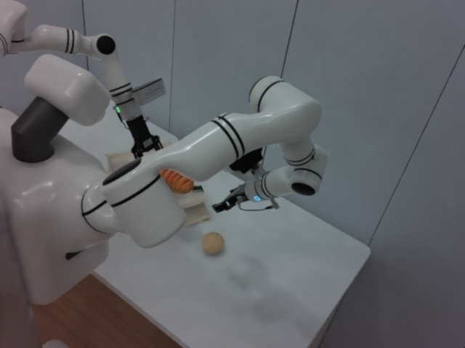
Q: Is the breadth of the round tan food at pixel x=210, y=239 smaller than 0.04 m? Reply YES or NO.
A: NO.
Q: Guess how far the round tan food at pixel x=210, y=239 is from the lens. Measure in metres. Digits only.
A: 1.25
